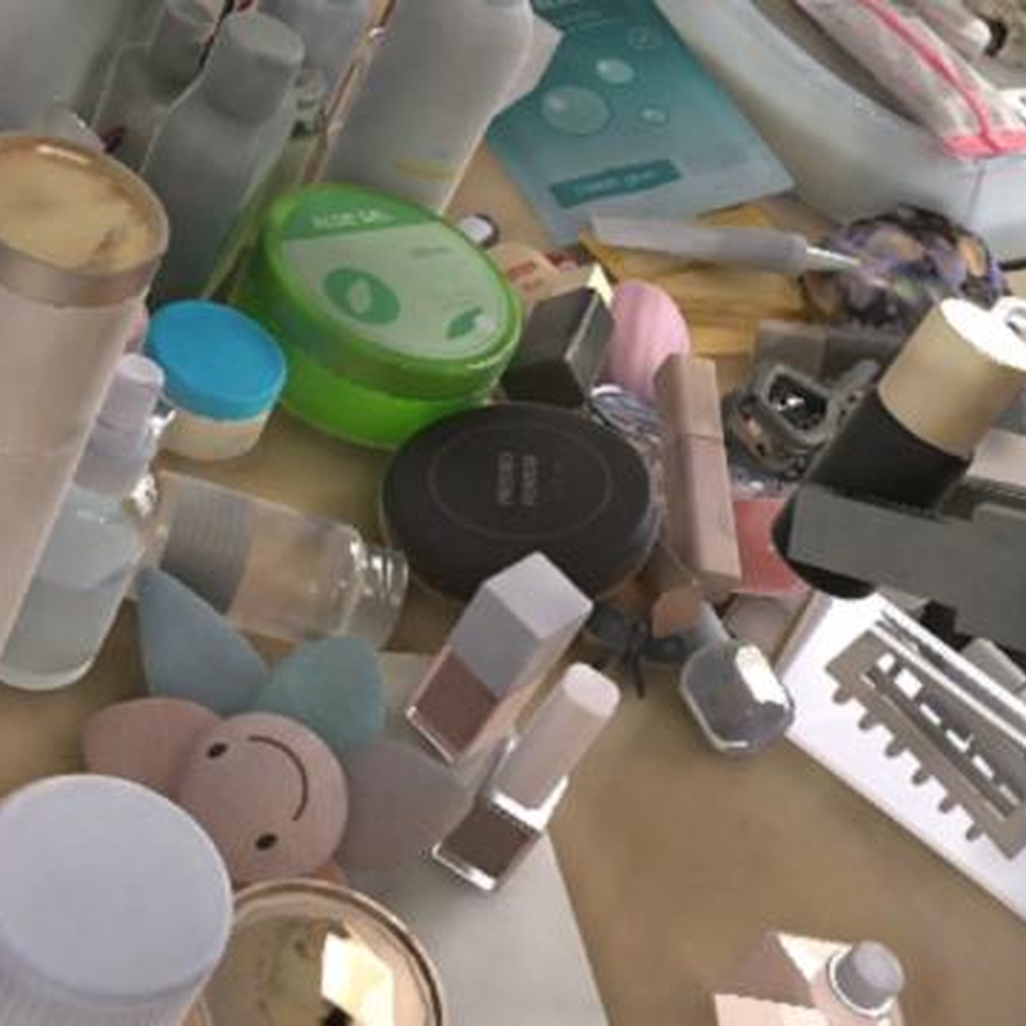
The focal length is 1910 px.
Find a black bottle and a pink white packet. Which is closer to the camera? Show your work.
Black bottle: pixel (859, 468), depth ~ 39.8 cm
Pink white packet: pixel (947, 109), depth ~ 91.6 cm
Comparison: 39.8 < 91.6
Answer: black bottle
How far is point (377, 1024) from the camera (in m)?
0.427
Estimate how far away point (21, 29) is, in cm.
59.6
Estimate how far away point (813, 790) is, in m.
0.648
